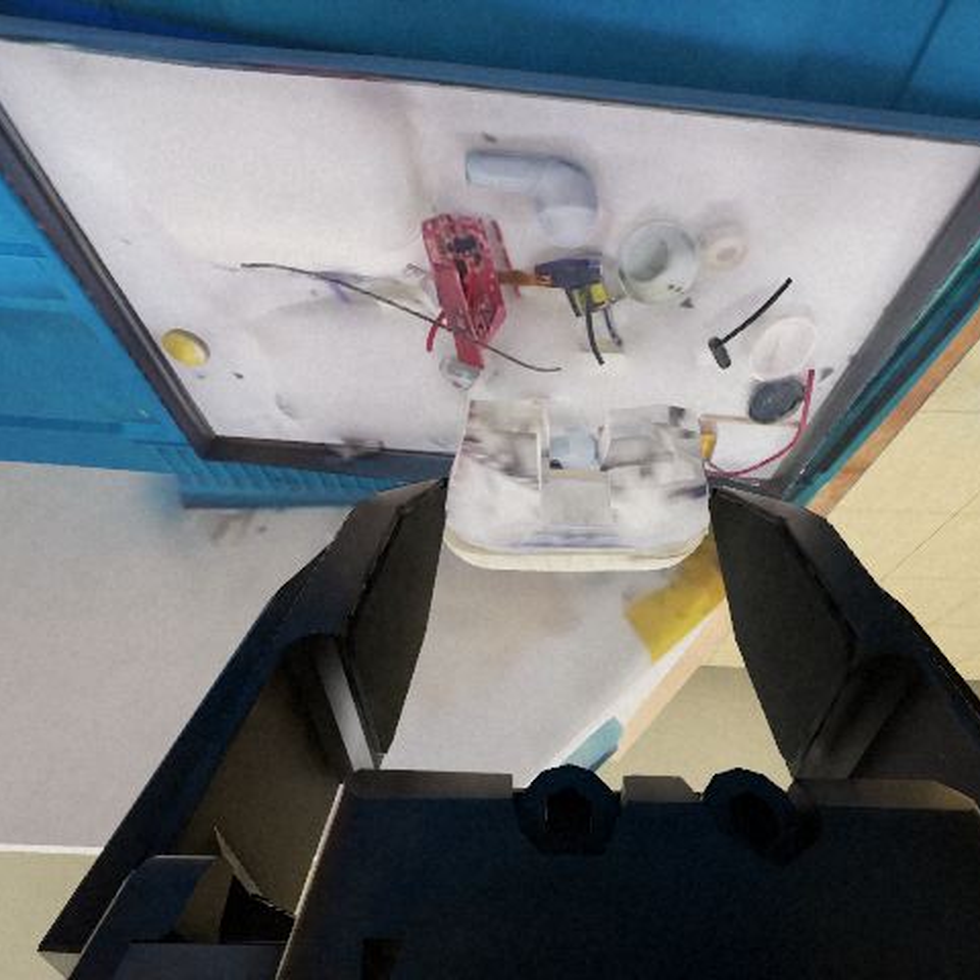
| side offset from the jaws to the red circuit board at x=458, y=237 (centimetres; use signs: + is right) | -2.6 |
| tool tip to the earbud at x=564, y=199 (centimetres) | 5.7 |
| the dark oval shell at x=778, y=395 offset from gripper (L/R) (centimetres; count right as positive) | 5.7 |
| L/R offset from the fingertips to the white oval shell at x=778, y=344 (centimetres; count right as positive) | 5.1 |
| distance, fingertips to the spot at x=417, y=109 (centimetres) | 7.7 |
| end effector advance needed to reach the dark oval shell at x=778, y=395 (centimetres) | 4.0 |
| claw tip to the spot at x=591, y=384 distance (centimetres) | 4.3 |
